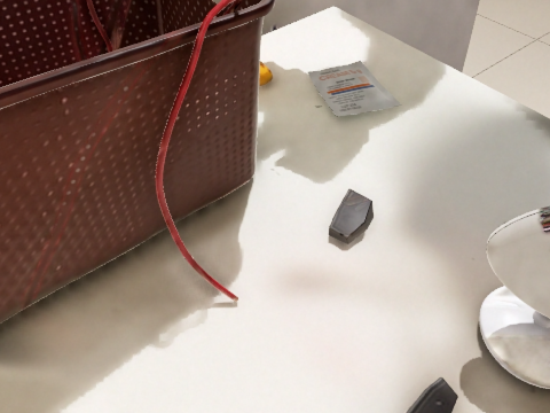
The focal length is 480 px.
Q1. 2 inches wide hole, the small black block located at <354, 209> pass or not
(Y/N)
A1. Y

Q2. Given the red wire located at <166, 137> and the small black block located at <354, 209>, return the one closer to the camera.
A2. The red wire

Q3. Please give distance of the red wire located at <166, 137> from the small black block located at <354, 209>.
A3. 5.6 inches

